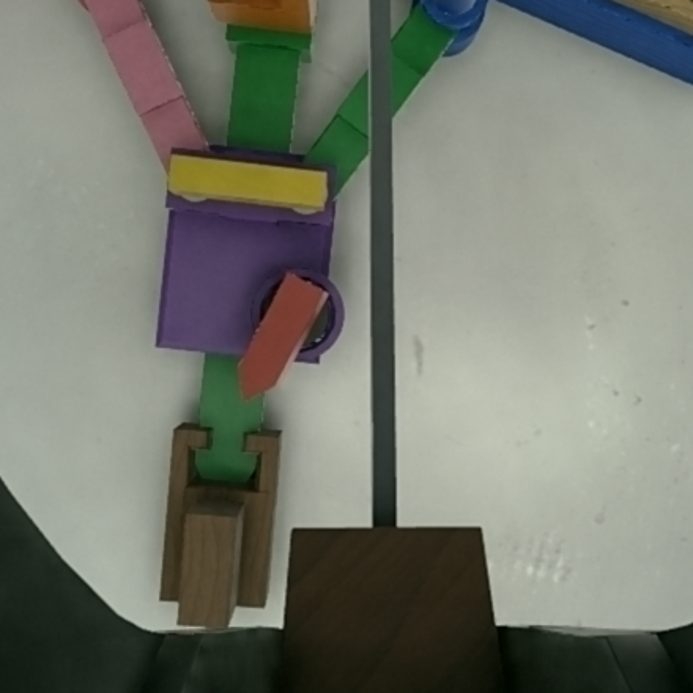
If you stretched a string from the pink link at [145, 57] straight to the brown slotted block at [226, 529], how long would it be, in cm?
17.1 cm
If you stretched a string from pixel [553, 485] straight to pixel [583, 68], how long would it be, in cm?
16.9 cm
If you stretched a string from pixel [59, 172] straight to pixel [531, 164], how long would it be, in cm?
18.7 cm
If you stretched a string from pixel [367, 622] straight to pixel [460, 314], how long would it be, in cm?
26.8 cm
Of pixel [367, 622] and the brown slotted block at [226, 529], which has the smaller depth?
Pixel [367, 622]
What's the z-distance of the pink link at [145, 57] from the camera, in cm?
31.7 cm
